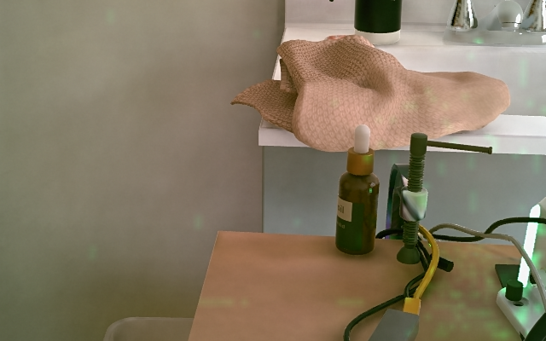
Please determine whether point <86, 158> is closer to the camera than the small dropper bottle at <353, 198>. Return a boolean.
false
What distance is the faucet handle at <462, 20> from the camera at (metres)?
approx. 1.32 m
Who is nearer to the camera, the pinkish-beige towel at <345, 83> or point <75, 95>?
the pinkish-beige towel at <345, 83>
Estimate depth: point <544, 24>. [metres]
approx. 1.31 m
Point <105, 97> is how far from the camera (metres)?
approx. 1.48 m
In this picture, how far from the camera is point <143, 16> (metres)?
approx. 1.43 m
Need depth of point <91, 173> from the camera. [metres]
approx. 1.53 m
Is the gap between the camera and point <304, 30> smaller than 1 m? Return a boolean.
false
